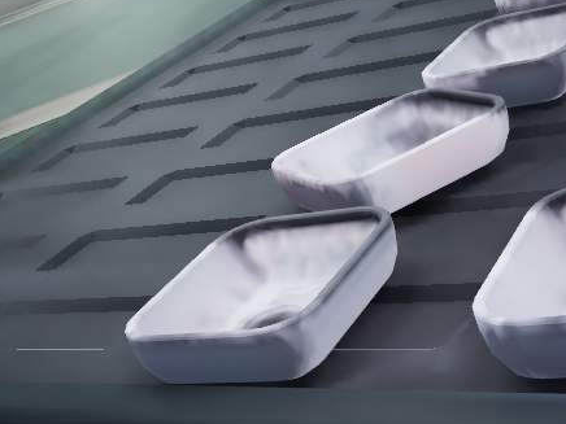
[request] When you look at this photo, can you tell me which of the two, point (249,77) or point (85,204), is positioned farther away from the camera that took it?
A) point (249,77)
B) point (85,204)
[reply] A
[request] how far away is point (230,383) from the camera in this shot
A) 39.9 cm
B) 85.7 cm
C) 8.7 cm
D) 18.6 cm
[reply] D
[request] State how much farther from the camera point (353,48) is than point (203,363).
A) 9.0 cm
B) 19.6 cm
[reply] B
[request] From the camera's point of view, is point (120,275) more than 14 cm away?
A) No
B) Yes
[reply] B
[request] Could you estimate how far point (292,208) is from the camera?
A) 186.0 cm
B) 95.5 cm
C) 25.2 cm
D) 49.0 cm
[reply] C
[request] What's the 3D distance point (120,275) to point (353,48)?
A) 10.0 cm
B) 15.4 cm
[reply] B
